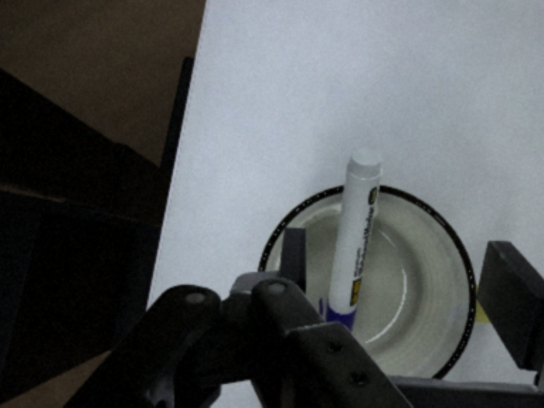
* **point-to-point distance the point at (506, 87)–the white pen at (360, 227):** 16.6 cm
* **the white pen at (360, 227) camera range:** 22.4 cm
* **viewer distance to the point at (78, 20):** 109.7 cm
* **the point at (489, 174) depth estimate:** 31.5 cm
* **the point at (245, 125) camera range:** 32.5 cm
* **the point at (506, 87) vs the point at (47, 257) nearer:** The point at (506, 87)
* **distance camera to the point at (208, 12):** 33.3 cm
